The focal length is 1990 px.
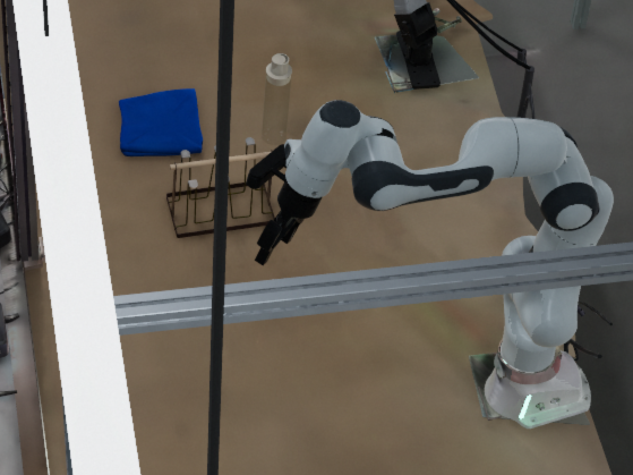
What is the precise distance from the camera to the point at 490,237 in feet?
14.856

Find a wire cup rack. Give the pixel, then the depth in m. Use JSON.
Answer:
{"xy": [173, 195], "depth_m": 4.452}

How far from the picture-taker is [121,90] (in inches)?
188.17

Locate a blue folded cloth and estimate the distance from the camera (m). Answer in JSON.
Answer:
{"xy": [159, 130], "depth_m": 4.659}

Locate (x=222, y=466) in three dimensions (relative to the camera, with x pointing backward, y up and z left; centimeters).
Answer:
(-406.5, -46.6, 19.2)

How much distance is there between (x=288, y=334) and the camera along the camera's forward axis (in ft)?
14.123

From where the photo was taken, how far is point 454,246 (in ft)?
14.775

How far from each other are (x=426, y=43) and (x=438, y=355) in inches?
35.67

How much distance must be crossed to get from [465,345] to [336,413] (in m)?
0.342

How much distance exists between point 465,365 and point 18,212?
1.013 m

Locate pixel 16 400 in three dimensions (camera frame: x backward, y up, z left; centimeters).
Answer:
(-416.1, -34.0, 62.6)

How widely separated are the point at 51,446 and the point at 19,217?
1.708ft

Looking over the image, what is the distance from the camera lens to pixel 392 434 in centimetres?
414.2

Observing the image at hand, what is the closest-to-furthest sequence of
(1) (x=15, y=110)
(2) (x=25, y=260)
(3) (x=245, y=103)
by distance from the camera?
(1) (x=15, y=110) → (2) (x=25, y=260) → (3) (x=245, y=103)

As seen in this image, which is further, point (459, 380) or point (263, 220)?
point (263, 220)

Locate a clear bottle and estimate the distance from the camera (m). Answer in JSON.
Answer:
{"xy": [279, 126], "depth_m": 4.634}

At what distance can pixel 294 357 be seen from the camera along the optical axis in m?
4.264

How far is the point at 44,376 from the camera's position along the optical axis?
419.1 cm

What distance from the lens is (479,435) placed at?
4.153 metres

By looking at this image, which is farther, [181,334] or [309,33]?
[309,33]
